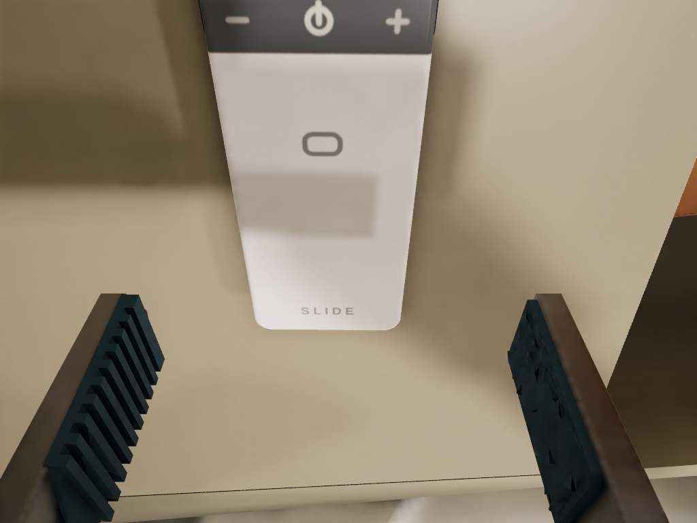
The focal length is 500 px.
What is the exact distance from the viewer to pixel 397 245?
6.55 inches

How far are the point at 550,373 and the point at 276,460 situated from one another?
24.6 cm

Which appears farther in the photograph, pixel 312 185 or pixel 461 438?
pixel 461 438

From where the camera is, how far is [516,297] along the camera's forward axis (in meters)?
0.212

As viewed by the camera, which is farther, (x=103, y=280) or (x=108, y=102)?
(x=103, y=280)

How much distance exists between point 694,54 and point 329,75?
0.105 meters

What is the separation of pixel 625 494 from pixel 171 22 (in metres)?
0.150

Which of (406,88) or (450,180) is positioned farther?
(450,180)

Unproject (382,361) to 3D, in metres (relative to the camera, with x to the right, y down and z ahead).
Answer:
(0.016, 0.048, 0.242)

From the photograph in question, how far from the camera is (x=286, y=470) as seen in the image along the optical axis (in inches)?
12.56

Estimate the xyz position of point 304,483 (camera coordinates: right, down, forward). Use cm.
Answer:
(-2.9, 14.6, 33.2)

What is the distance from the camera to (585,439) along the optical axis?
90mm

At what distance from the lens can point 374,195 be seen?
6.02 inches

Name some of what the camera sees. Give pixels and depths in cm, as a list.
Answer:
- white air conditioner remote [308,263]: 17.2 cm

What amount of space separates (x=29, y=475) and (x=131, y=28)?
0.114 m

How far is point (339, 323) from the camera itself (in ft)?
0.632

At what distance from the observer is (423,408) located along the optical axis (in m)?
0.270

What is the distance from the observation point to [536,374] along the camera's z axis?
0.356ft
